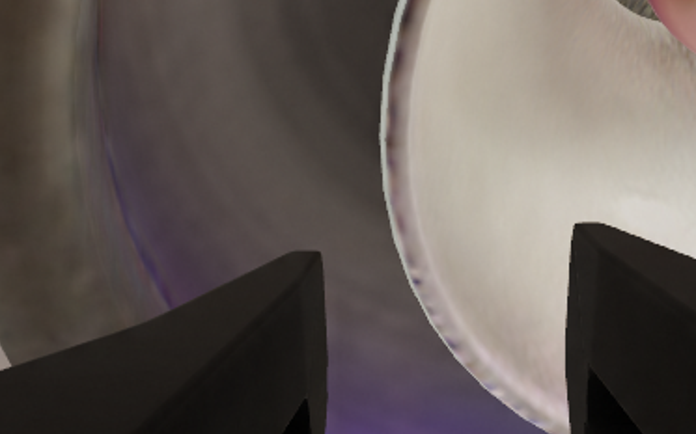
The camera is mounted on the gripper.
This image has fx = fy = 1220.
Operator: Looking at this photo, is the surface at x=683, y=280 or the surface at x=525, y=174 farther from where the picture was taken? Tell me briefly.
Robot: Probably the surface at x=525, y=174.
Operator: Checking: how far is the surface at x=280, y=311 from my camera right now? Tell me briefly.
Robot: It's about 8 centimetres away.
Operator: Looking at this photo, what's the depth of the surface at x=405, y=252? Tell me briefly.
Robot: Roughly 15 centimetres.
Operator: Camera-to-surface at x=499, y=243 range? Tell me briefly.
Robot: Roughly 17 centimetres.
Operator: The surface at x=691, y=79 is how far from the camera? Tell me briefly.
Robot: That's 21 centimetres.
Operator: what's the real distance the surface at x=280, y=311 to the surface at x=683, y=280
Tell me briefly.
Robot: approx 3 centimetres
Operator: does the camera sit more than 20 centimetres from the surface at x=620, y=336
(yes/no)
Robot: No
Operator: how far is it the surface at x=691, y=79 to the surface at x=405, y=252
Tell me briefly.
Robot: They're about 8 centimetres apart.
